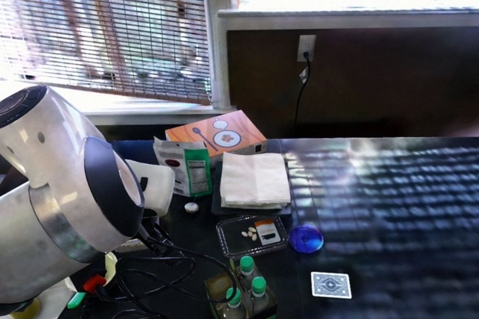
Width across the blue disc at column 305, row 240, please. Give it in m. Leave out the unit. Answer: 0.089
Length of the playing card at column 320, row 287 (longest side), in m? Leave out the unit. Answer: 0.088
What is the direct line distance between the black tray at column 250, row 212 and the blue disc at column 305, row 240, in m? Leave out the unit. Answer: 0.161
